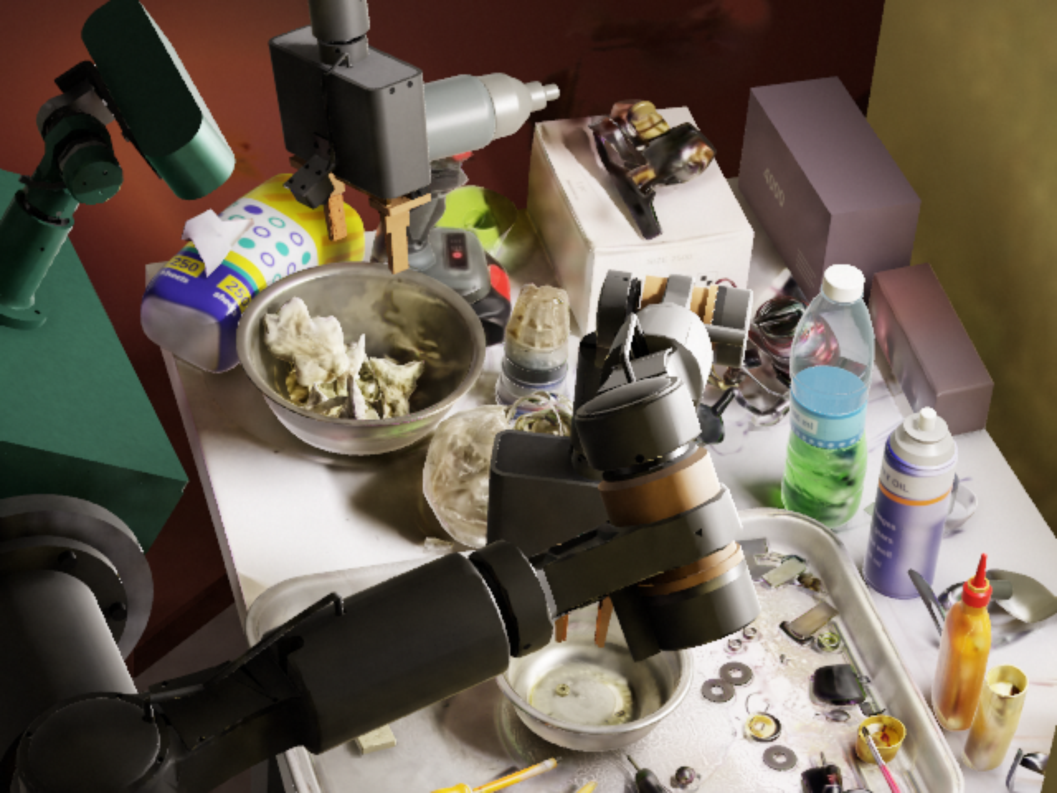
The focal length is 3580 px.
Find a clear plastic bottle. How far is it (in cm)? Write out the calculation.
Position in the image: (821, 484)
Endpoints: (789, 404), (866, 409)
Apparent size = √((866 − 789)² + (409 − 404)²) = 77 px
Real size ≈ 5.6 cm
Distance = focal length × real size / apparent size = 3580 × 5.6 / 77 = 260.4 cm
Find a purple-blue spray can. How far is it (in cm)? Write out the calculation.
Position in the image: (914, 470)
Endpoints: (875, 496), (947, 509)
Apparent size = √((947 − 875)² + (509 − 496)²) = 73 px
Real size ≈ 5.3 cm
Distance = focal length × real size / apparent size = 3580 × 5.3 / 73 = 259.9 cm
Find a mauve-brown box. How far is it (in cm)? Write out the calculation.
Position in the image: (909, 318)
Endpoints: (891, 371), (965, 331)
Apparent size = √((965 − 891)² + (371 − 331)²) = 84 px
Real size ≈ 6.9 cm
Distance = focal length × real size / apparent size = 3580 × 6.9 / 84 = 294.1 cm
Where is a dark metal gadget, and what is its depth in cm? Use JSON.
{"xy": [659, 141], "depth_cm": 286.7}
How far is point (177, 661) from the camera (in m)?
3.654
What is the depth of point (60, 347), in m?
2.186
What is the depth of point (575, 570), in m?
1.981
